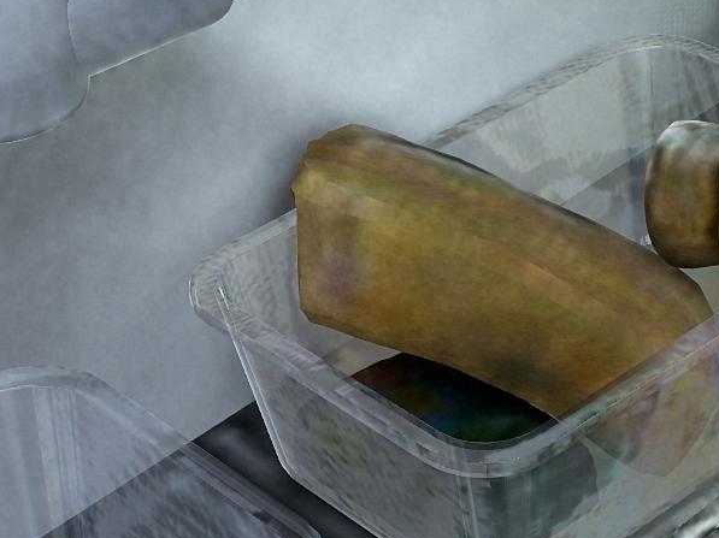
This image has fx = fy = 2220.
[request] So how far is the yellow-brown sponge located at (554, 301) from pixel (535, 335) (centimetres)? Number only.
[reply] 0.9
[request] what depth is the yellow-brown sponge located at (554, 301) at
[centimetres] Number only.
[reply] 50.5
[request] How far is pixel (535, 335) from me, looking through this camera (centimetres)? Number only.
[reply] 50.7
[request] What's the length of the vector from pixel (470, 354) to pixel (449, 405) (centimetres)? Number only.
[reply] 2.5
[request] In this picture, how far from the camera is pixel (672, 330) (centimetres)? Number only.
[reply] 51.2
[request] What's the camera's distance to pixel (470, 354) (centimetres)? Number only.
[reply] 51.2
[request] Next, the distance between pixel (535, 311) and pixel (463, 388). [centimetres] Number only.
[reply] 4.0
